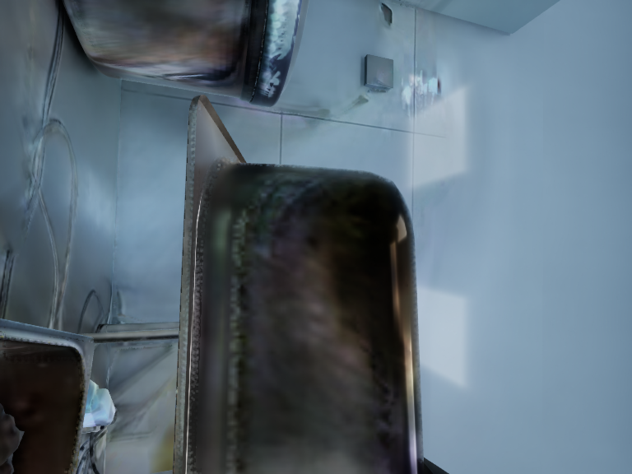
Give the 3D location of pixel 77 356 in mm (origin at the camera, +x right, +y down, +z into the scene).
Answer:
(-227, 114, 310)

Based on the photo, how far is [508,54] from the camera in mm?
1099

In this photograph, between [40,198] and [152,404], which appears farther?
[152,404]

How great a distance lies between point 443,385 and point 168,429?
2.524 ft

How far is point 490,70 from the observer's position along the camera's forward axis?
107.4 cm

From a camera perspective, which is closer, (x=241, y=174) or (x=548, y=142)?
(x=241, y=174)

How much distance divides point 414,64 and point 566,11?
71.1 centimetres

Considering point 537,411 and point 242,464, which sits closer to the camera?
point 242,464

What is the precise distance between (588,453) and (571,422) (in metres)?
0.150

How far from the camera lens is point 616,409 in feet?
4.005

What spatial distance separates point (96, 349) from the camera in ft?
2.101

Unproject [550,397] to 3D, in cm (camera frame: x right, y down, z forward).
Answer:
(81.1, 55.5, 112.3)

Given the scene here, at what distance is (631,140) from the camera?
1.278 metres

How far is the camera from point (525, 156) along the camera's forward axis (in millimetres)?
1112

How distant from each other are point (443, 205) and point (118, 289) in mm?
908

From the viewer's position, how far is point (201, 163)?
5.41 inches

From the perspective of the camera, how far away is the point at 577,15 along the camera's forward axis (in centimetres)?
120.2
